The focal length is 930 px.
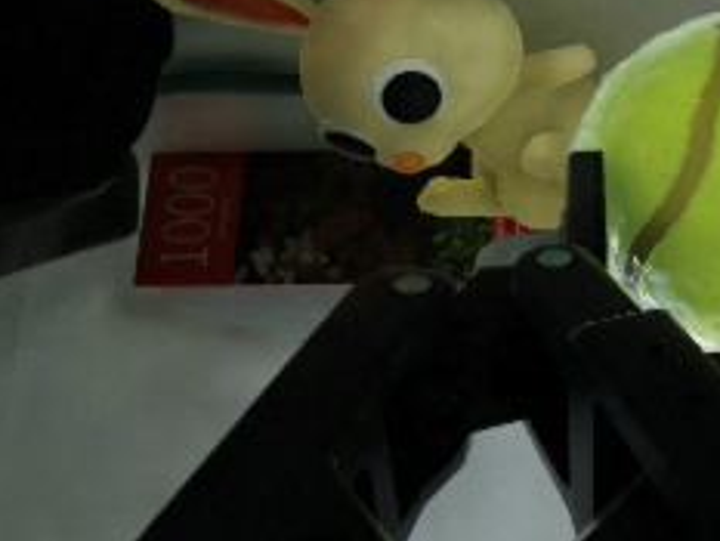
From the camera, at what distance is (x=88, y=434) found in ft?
1.719

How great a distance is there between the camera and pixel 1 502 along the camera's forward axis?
50.6 cm

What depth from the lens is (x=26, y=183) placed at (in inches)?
6.25

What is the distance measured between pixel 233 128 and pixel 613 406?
0.971 ft

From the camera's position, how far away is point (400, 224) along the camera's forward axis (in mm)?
367

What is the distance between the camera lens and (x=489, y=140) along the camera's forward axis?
0.257 m

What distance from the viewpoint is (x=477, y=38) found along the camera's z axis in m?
0.222

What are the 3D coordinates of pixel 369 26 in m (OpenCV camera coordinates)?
(0.004, -0.058, 0.223)

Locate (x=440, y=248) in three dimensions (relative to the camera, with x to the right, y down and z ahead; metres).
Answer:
(0.033, -0.009, 0.359)

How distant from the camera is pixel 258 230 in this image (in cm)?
38.4

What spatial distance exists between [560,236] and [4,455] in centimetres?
42.6

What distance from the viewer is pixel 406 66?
8.66 inches
